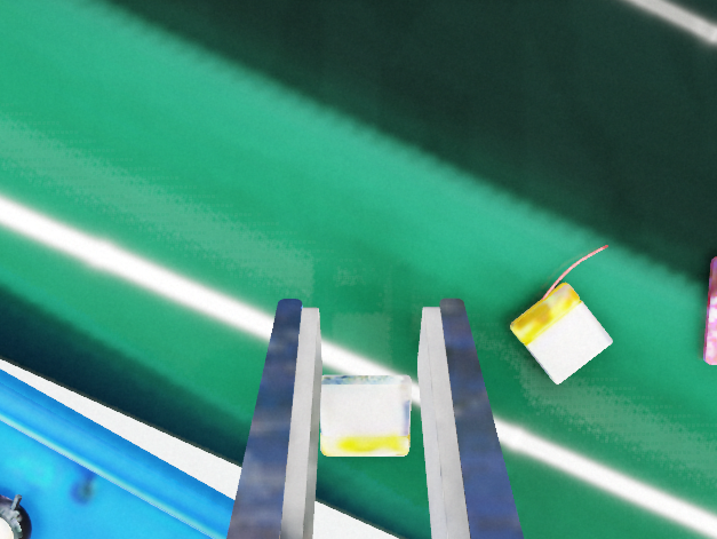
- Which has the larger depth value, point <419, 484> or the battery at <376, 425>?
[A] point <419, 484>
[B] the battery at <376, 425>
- [A] point <419, 484>
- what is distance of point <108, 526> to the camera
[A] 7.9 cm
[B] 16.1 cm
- [B] 16.1 cm
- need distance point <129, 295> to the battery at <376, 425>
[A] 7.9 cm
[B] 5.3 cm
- [A] 7.9 cm
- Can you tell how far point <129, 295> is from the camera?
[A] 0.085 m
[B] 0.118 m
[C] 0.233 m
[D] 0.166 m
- [D] 0.166 m
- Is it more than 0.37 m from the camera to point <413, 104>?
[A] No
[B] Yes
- [A] No
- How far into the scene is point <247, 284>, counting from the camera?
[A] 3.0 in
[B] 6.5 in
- [B] 6.5 in
